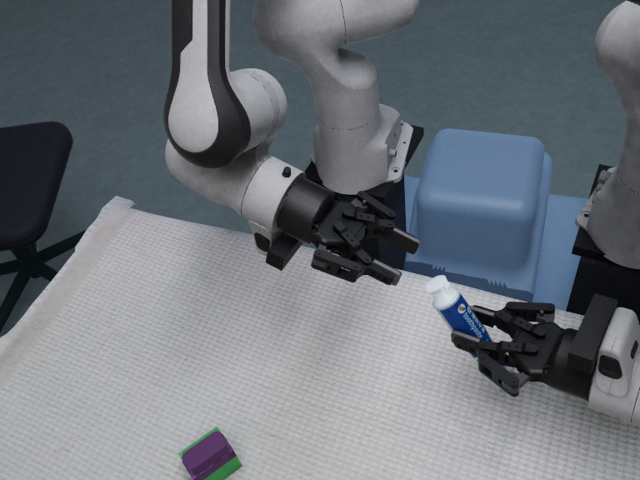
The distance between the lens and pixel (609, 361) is twenty-seven inches.
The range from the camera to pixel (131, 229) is forty-nine inches.
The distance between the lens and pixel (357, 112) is forty-three inches.
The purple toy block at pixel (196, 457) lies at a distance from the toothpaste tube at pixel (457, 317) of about fifteen inches.
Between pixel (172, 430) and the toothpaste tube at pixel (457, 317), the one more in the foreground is the toothpaste tube at pixel (457, 317).
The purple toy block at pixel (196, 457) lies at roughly thirty-three inches from the camera.
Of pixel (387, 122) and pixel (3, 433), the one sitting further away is pixel (387, 122).
